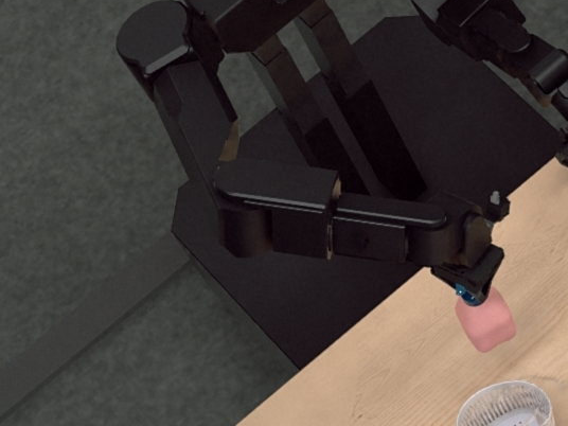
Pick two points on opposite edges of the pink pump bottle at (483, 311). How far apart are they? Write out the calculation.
Physical size ≈ 7.1 cm
Opposite edges: (460, 323), (505, 301)
Size in the image = √((505 - 460)² + (323 - 301)²) = 50 px
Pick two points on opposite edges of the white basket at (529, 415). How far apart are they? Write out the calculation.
Physical size ≈ 12.6 cm
Opposite edges: (464, 403), (550, 403)
Size in the image = 550 - 464 = 86 px
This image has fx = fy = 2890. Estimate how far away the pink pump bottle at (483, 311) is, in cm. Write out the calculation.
Depth = focal length · physical size / size in the image = 2890 · 7.1 / 50 = 410.4 cm
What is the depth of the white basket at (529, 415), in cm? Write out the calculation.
Depth = focal length · physical size / size in the image = 2890 · 12.6 / 86 = 423.4 cm
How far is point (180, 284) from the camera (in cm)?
530.3
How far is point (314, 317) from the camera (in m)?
4.900
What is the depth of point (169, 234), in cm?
534.2
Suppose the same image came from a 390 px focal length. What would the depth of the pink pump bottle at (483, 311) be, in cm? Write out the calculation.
Depth = focal length · physical size / size in the image = 390 · 7.1 / 50 = 55.4 cm
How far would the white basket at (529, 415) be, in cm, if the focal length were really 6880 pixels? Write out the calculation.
Depth = focal length · physical size / size in the image = 6880 · 12.6 / 86 = 1008.0 cm
